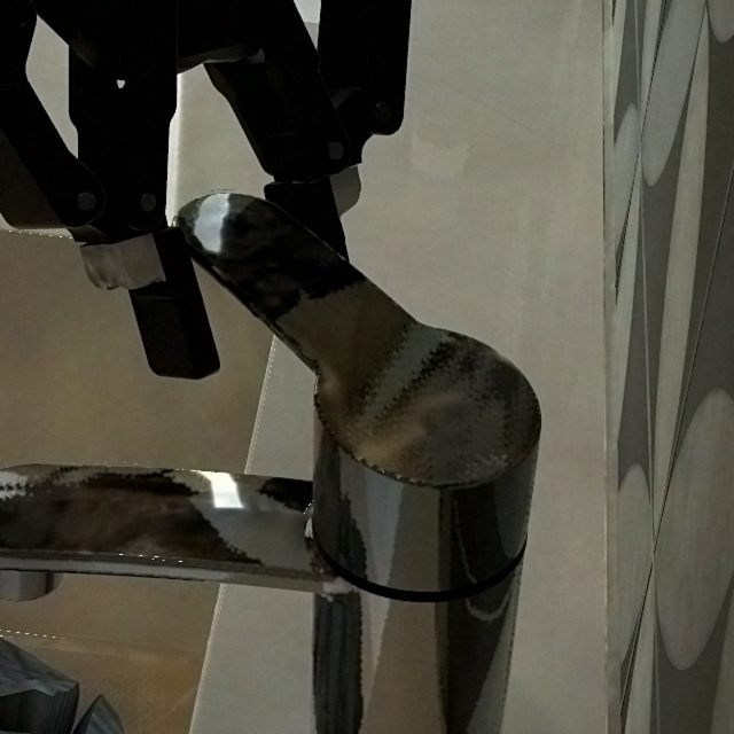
the faucet handle @ (401, 428) depth ... 479 millimeters
depth at the point at (290, 124) ... 540 millimeters
viewer distance to the point at (110, 401) ... 803 millimeters
proximity winner the point at (54, 407) vs the point at (265, 243) ... the point at (265, 243)
